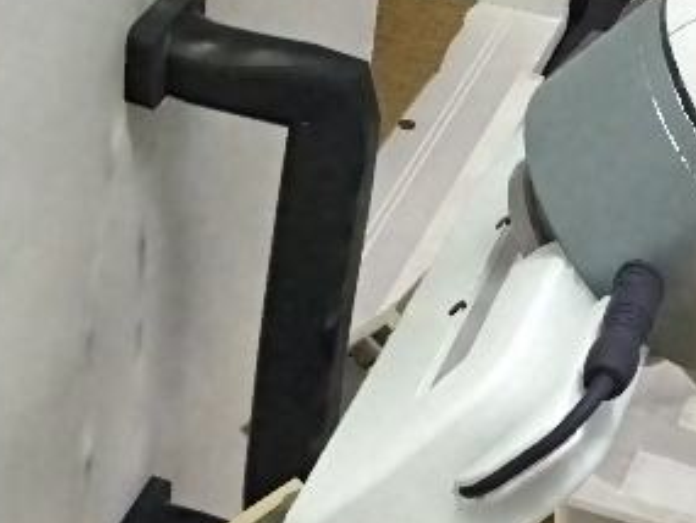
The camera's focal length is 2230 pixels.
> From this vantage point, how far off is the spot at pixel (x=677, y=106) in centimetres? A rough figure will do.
It's 51 cm away.
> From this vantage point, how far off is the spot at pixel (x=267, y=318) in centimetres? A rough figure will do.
It's 63 cm away.
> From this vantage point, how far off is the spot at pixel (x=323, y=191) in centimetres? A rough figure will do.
It's 60 cm away.
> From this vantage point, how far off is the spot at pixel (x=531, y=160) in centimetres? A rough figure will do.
It's 54 cm away.
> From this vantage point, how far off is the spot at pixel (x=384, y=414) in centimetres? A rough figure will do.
It's 54 cm away.
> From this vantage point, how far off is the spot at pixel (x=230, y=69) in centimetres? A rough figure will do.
It's 60 cm away.
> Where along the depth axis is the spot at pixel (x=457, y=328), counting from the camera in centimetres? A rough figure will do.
Roughly 56 cm.
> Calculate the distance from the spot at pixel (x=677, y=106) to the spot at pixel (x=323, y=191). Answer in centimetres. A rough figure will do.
Best guess: 13 cm.
